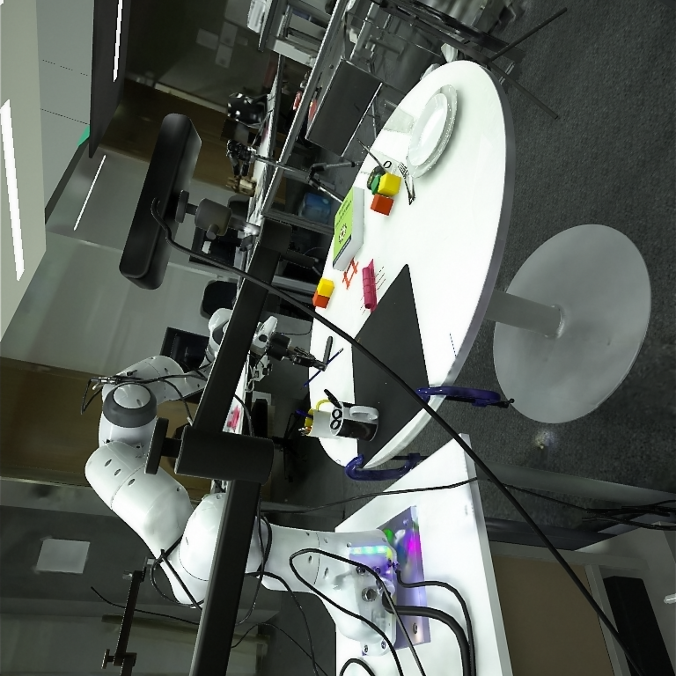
the small white plate at (430, 126) depth estimate ... 1.4 metres.
the pink holder at (370, 279) depth estimate ... 1.5 metres.
the black-white cup at (363, 424) depth estimate ... 1.3 metres.
the blue clamp at (487, 395) depth estimate ... 1.1 metres.
the green book at (351, 213) depth estimate ... 1.8 metres.
point (172, 520) depth estimate ... 0.9 metres.
